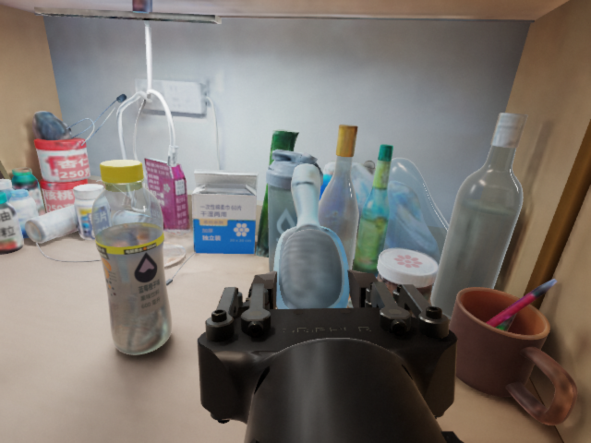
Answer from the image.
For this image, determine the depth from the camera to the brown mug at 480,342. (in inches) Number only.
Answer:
14.1
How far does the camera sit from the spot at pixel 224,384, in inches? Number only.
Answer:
4.1
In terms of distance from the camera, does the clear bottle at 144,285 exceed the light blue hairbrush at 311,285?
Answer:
Yes
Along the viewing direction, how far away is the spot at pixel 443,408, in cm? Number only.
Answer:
10.9
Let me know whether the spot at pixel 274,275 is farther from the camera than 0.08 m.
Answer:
Yes
